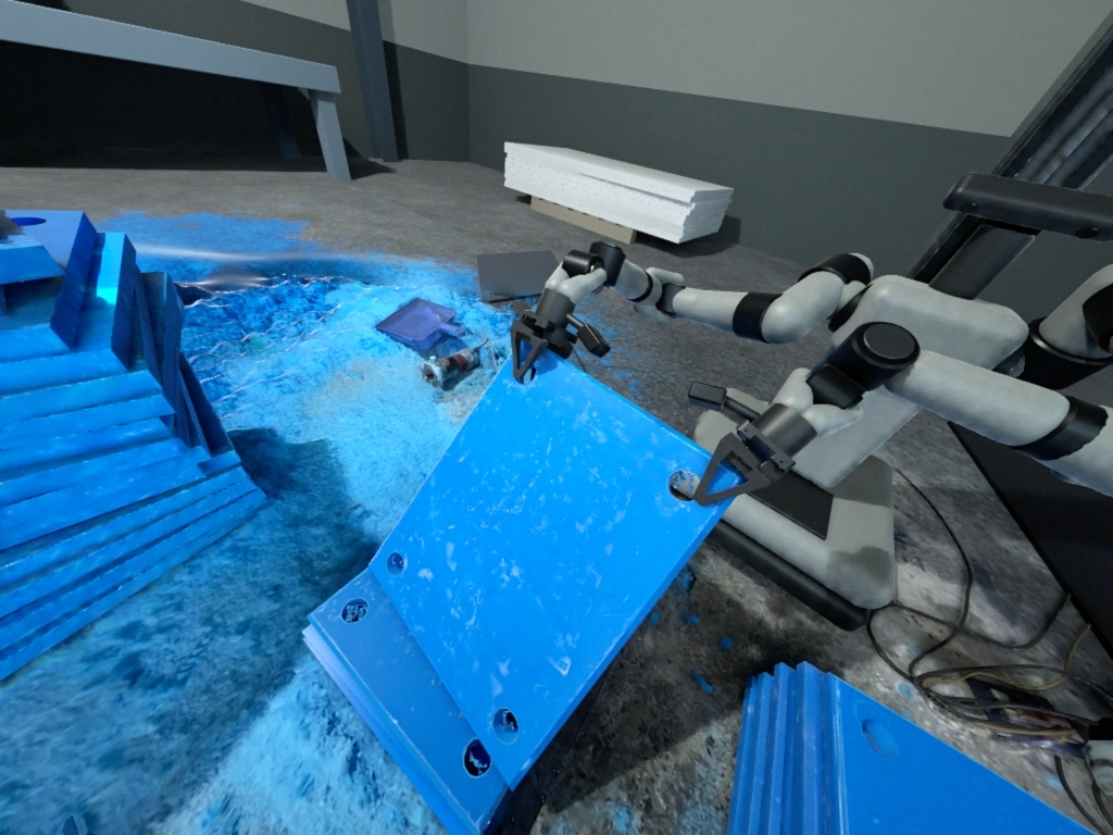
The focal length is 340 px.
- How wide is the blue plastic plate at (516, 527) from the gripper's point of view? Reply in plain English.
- About 15.2 inches, judging by the image.
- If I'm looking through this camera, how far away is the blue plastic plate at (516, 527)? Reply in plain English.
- Roughly 19.4 inches from the viewpoint.
